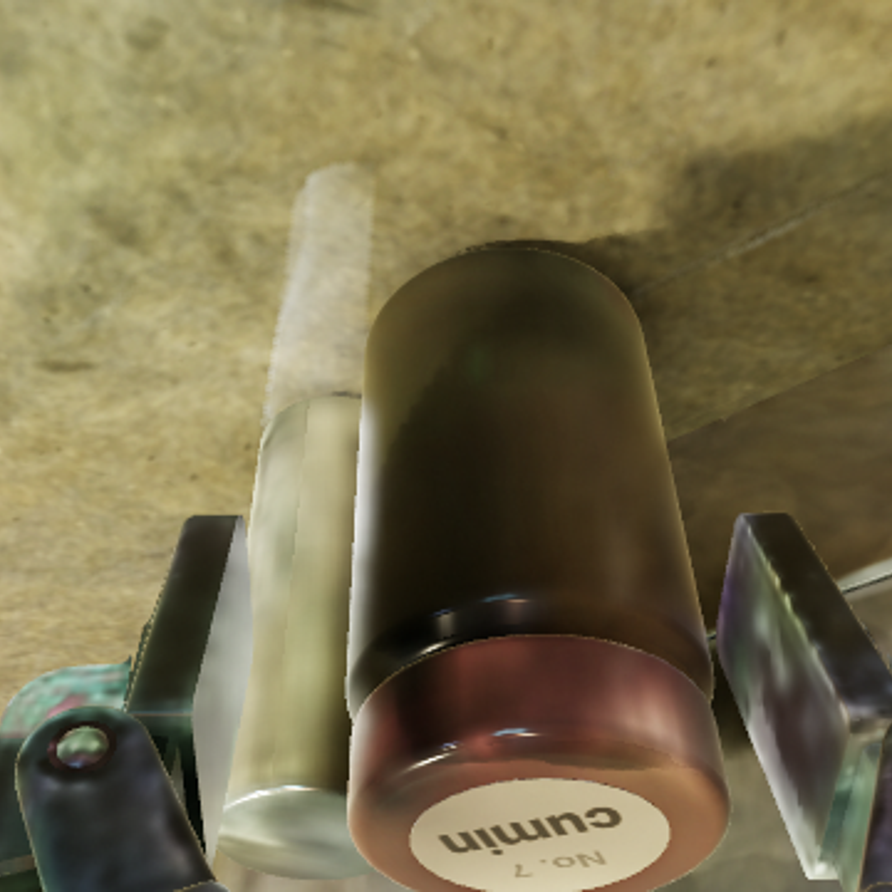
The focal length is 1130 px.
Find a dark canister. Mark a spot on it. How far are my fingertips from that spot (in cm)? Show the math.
Where the fingertips would meet: at (481, 554), depth ≈ 14.5 cm
Dark canister: at (543, 519), depth ≈ 13.9 cm
Ahead = object depth − fingertip depth = 13.9 − 14.5 = -0.6 cm
Right of the fingertips ≈ 0.7 cm
Down from the fingertips ≈ -0.5 cm
Total distance = √(ahead² + right² + down²) = √((-0.6)² + 0.7² + (-0.5)²) = 1.0 cm
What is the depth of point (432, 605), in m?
0.14
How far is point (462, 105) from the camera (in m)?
0.17
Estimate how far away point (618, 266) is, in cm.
18.5
